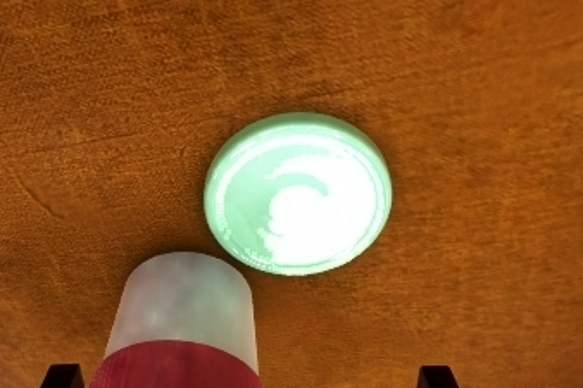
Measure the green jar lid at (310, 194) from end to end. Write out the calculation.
Physical span ≈ 8.3 cm
Opposite edges: (203, 194), (391, 194)
Span in pixels = 391 - 203 = 188 px
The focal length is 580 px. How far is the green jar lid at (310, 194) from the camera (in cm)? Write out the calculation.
Depth = focal length * physical span / span in pixels = 580 * 8.3 / 188 = 25.6 cm
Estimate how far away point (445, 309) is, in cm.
32.0
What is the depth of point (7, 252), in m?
0.29
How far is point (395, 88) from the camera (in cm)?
23.2
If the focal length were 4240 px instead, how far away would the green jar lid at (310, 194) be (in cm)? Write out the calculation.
Depth = focal length * physical span / span in pixels = 4240 * 8.3 / 188 = 187.2 cm
